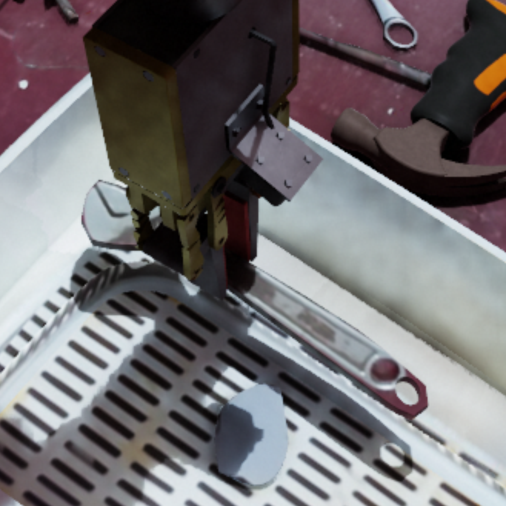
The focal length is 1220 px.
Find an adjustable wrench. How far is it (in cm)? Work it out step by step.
Pixel: (326, 331)
Opposite edges: (309, 350), (335, 315)
Size in pixels = sqrt((335 - 309)**2 + (350 - 315)**2) = 44 px
Actual size ~ 2.3 cm
Distance from the camera = focal length * actual size / size in pixels = 1220 * 2.3 / 44 = 63.8 cm
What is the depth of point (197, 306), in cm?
68.4
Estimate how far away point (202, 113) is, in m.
0.492
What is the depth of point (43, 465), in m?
0.624
